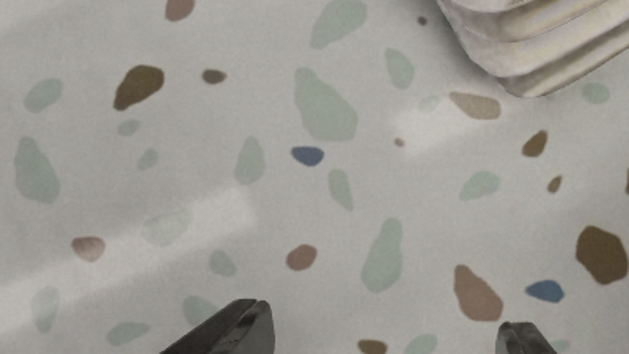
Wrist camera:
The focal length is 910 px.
How far off are the gripper fingertips from the spot at (367,121) (cm)? Just the number.
=> 14.6
